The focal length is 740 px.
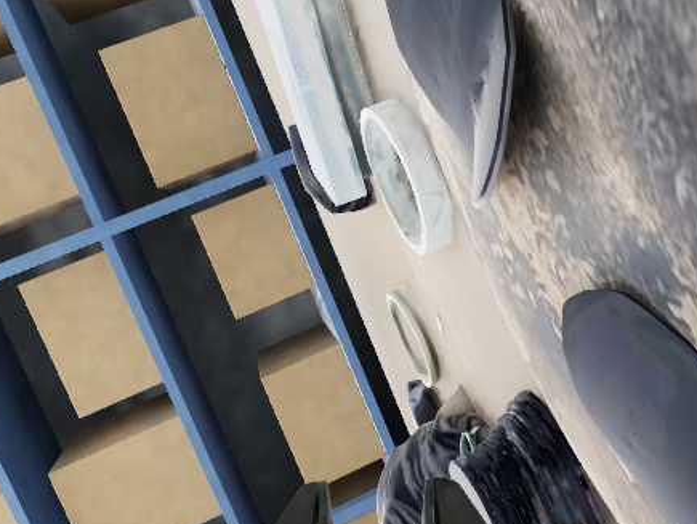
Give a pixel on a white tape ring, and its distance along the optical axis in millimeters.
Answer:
(391, 122), 394 millimeters

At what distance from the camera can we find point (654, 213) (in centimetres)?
17.5

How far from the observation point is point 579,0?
0.169m

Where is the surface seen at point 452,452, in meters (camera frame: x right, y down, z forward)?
(0.073, 0.132, 0.519)

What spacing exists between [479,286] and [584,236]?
189 mm

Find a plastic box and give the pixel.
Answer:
[316, 8]

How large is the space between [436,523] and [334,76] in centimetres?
38.7

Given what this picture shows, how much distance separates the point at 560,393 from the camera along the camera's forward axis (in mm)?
303

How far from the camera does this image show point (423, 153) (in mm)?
386

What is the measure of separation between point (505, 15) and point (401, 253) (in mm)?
399

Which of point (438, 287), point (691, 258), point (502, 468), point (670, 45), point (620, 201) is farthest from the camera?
point (438, 287)

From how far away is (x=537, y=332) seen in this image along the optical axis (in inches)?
11.76

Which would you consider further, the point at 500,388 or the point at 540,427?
the point at 500,388

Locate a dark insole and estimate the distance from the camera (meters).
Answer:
(470, 58), 0.235 meters

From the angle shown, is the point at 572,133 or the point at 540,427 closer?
the point at 572,133

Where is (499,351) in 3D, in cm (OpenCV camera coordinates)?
(8.7, 5.2, 42.6)

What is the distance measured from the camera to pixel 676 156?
0.513 ft

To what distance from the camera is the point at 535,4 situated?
0.620ft

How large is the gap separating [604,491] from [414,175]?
0.176 meters

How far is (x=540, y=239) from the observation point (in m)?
0.255
